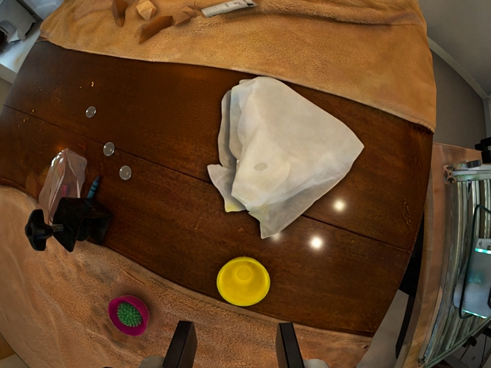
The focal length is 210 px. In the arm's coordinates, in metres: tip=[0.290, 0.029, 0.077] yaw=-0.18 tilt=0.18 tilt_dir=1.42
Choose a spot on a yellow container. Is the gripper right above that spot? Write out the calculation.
Yellow container: pixel (237, 273)
Spot straight below the gripper: (241, 260)
Error right in the picture ≈ -0.005 m
Error up in the picture ≈ -0.019 m
Picture right, in the arm's axes = (cos(yaw), sin(yaw)) = (cos(-0.18), sin(-0.18)) = (0.984, -0.179)
Picture up, in the arm's axes = (-sin(yaw), cos(yaw)) = (0.179, 0.984)
Move = error right × picture right + error up × picture up = -0.005 × (0.984, -0.179) + (-0.019) × (0.179, 0.984) = (-0.008, -0.018) m
Target = tip + move = (0.290, 0.029) + (-0.008, -0.018) = (0.282, 0.011) m
Distance to move = √((-0.008)² + (-0.018)²) = 0.01970 m
Lined up (within 0.02 m)? 0.01970 < 0.02, so yes
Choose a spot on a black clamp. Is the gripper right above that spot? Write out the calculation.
Black clamp: pixel (75, 216)
Spot straight below the gripper: (241, 260)
Error right in the picture ≈ -0.193 m
Error up in the picture ≈ 0.051 m
Picture right, in the arm's axes = (cos(yaw), sin(yaw)) = (cos(-0.18), sin(-0.18)) = (0.984, -0.179)
Picture up, in the arm's axes = (-sin(yaw), cos(yaw)) = (0.179, 0.984)
Move = error right × picture right + error up × picture up = -0.193 × (0.984, -0.179) + 0.051 × (0.179, 0.984) = (-0.181, 0.085) m
Target = tip + move = (0.290, 0.029) + (-0.181, 0.085) = (0.109, 0.114) m
Distance to move = √((-0.181)² + 0.085²) = 0.200 m
Lined up (within 0.02 m)? 0.200 ≥ 0.02, so no
